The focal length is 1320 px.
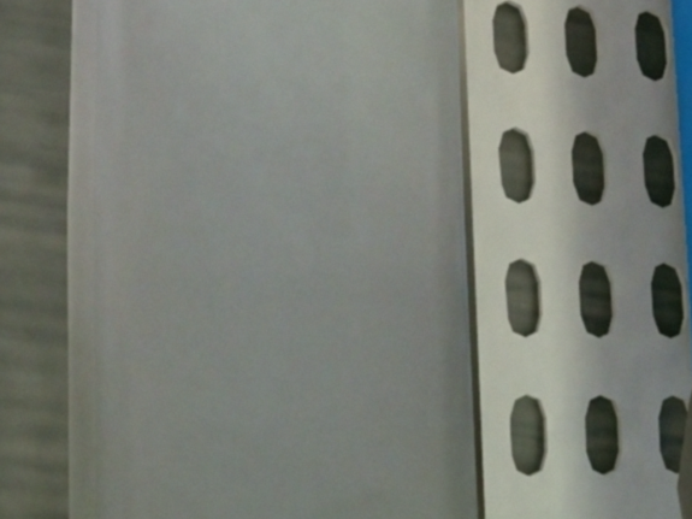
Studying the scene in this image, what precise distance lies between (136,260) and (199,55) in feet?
0.034

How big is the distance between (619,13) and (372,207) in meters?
0.128

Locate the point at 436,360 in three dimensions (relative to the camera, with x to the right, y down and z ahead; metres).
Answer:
(0.004, 0.005, 0.063)

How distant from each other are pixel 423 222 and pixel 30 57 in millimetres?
113

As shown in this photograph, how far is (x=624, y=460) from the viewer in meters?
0.173

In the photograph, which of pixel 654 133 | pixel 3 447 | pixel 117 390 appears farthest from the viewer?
pixel 654 133

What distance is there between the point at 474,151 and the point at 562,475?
43 millimetres

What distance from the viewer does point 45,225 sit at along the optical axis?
16.3 centimetres

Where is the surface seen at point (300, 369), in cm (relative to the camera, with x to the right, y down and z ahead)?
(-0.2, 0.5, 6.2)

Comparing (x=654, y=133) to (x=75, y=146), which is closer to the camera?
(x=75, y=146)

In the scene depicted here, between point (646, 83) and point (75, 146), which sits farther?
point (646, 83)

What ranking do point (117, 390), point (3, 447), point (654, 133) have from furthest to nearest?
point (654, 133) > point (3, 447) > point (117, 390)

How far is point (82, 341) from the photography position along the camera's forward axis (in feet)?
0.201

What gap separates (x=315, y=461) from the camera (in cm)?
6.1

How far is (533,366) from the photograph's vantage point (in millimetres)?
172

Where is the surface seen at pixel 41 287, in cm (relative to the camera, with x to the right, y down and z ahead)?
(-3.8, 0.3, 16.2)

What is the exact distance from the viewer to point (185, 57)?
6.3cm

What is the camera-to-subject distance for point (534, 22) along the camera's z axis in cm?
18.0

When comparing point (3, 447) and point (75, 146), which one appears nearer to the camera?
point (75, 146)

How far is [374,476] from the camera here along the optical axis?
0.062 m

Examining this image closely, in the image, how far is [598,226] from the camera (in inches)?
6.98

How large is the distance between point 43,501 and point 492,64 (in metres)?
0.081
